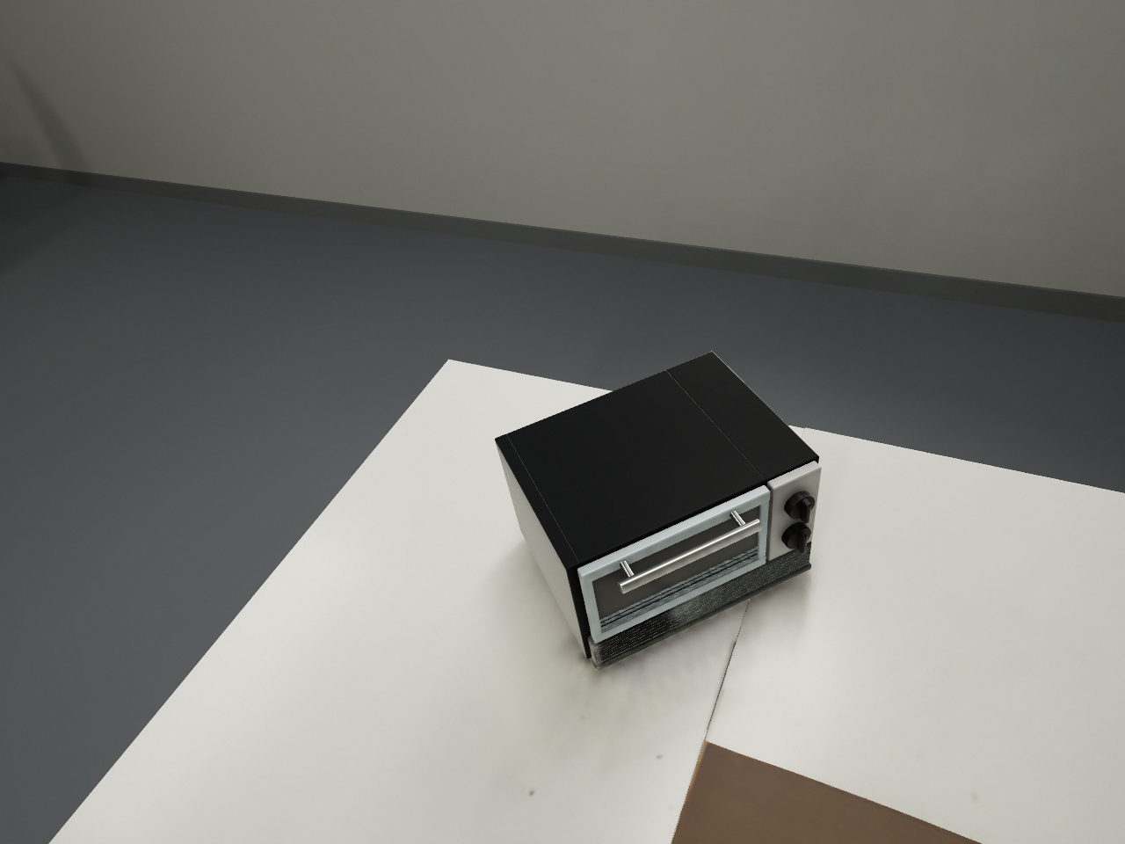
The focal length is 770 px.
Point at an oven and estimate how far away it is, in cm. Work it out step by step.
Position in the image: (696, 498)
Endpoints: (536, 559), (797, 434)
Apparent size = sqrt((797 - 536)^2 + (559 - 434)^2) = 289 px
True size: about 32.1 cm
Depth = focal length * true size / apparent size = 770 * 32.1 / 289 = 85.5 cm
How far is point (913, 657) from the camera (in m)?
0.829
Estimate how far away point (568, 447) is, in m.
0.863
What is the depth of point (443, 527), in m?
1.055
